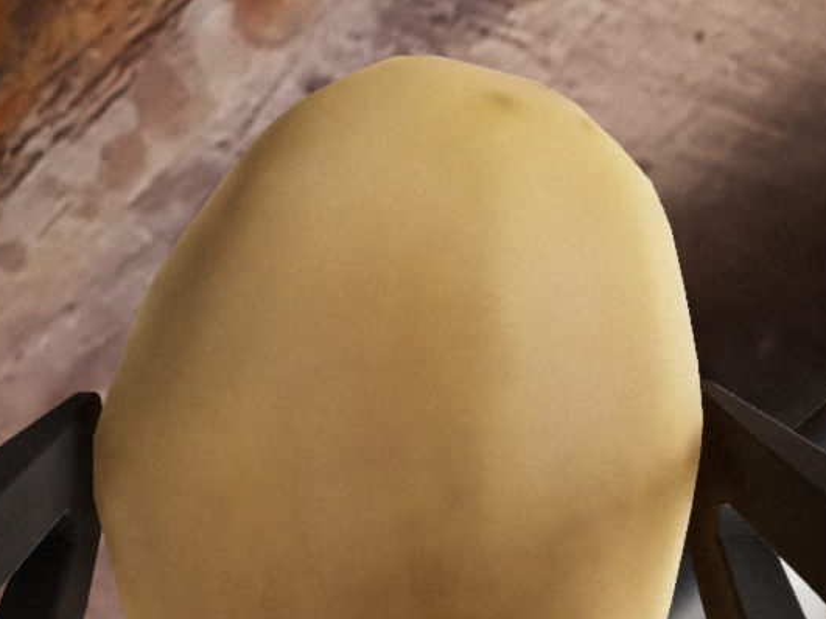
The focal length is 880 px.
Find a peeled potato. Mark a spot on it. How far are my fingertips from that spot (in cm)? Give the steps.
Where the fingertips would meet: at (387, 425), depth ≈ 11.4 cm
Peeled potato: at (448, 380), depth ≈ 8.3 cm
Forward = object depth - fingertip depth = 8.3 - 11.4 = -3.1 cm
Right of the fingertips ≈ 0.5 cm
Down from the fingertips ≈ -1.2 cm
Straight-line distance = √(forward² + right² + down²) = √((-3.1)² + 0.5² + (-1.2)²) = 3.4 cm
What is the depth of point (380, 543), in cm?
8.3
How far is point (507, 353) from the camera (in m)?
0.084
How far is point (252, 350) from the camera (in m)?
0.089
